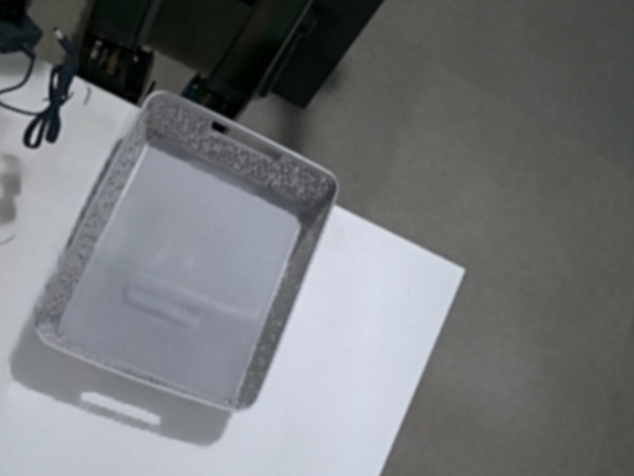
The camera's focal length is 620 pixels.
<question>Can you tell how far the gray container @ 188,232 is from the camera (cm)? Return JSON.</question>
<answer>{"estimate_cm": 91.7}</answer>
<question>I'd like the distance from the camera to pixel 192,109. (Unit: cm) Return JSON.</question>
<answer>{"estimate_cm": 83.4}</answer>
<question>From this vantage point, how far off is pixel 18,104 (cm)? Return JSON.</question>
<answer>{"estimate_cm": 88.3}</answer>
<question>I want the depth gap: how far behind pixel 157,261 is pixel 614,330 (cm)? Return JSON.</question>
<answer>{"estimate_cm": 114.0}</answer>
